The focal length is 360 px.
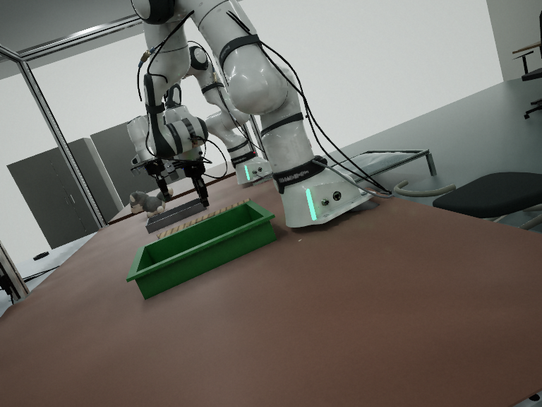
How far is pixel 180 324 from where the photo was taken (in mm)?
667

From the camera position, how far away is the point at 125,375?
0.568m

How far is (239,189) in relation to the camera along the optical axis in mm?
1935

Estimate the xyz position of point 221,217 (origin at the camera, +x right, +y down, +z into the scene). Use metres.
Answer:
(-0.154, 0.045, 1.130)

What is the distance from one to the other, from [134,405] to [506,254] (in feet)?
1.800

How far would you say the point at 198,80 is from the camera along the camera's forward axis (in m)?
1.787

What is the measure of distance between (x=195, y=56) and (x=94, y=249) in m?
1.036

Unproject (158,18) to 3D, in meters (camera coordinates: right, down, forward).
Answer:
(-0.261, -0.427, 0.844)

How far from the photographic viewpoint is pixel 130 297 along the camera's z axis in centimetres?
91.1

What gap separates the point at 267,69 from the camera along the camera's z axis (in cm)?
77.3

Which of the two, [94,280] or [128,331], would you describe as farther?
[94,280]

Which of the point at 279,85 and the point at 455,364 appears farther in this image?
the point at 279,85

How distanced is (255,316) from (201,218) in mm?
944

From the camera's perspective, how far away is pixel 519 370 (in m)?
0.330

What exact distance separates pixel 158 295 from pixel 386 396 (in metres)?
0.623

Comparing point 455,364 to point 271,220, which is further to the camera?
point 271,220

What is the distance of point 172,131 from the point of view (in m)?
1.096
